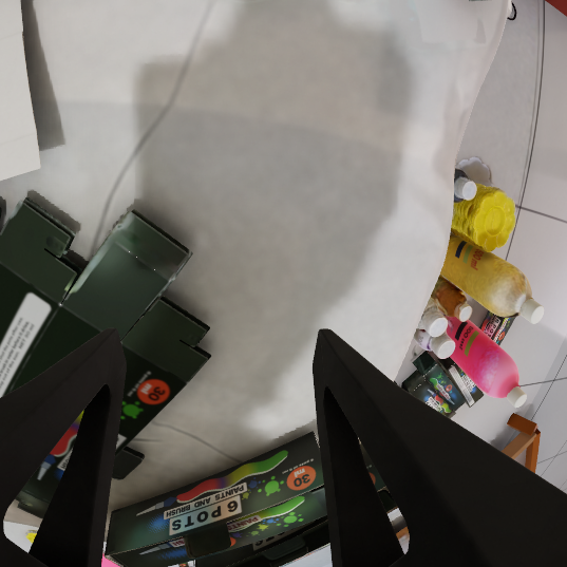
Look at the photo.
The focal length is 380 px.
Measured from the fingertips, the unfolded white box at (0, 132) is 11.1 cm away.
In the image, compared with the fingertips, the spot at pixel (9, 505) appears lower.
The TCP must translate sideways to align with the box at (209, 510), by 1.2 cm left.
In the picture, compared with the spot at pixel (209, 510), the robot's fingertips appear higher.
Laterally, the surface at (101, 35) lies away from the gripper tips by 4.5 cm left.
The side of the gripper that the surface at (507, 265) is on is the right.
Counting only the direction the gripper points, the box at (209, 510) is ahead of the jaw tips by 1.8 cm.
